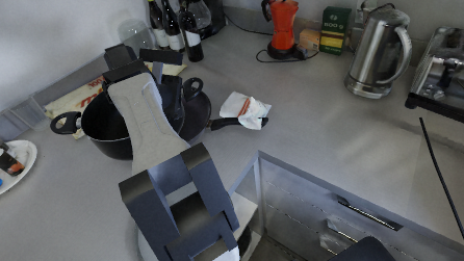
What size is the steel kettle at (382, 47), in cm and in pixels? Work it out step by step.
Real size: about 28.9 cm
Edges: (368, 98), (394, 8)
Size in the image = sqrt((394 - 368)^2 + (98 - 8)^2) = 94 px
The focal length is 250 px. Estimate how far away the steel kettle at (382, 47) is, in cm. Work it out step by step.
Depth = focal length * real size / size in the image = 250 * 28.9 / 94 = 76.9 cm
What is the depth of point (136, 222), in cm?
23.5
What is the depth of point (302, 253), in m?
1.232
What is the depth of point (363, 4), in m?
0.914
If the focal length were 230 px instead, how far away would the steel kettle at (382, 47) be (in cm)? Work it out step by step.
Depth = focal length * real size / size in the image = 230 * 28.9 / 94 = 70.7 cm
